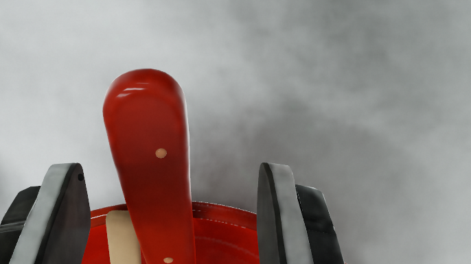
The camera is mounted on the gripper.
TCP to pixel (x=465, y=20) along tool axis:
0.09 m
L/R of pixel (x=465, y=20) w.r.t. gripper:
right
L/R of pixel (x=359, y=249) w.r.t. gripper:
right
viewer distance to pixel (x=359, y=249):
0.22 m
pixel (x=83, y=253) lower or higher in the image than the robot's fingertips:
lower
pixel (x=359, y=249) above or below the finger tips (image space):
below
